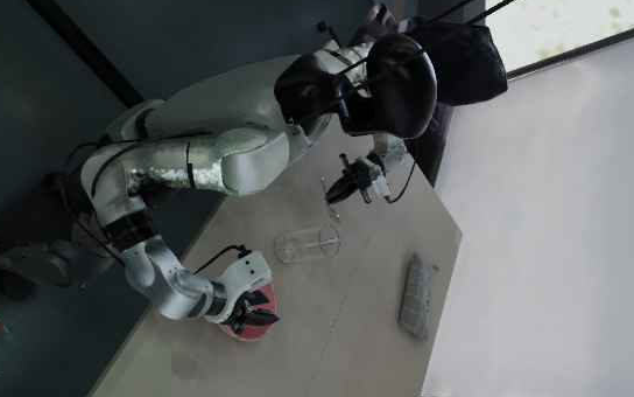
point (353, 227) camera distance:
1.4 meters
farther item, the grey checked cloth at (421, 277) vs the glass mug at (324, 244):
The grey checked cloth
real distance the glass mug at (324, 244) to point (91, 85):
1.1 meters
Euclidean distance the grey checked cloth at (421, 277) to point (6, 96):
1.3 meters
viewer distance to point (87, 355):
1.6 meters
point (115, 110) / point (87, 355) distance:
0.8 meters
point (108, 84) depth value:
1.7 meters
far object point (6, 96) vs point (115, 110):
Point (115, 110)
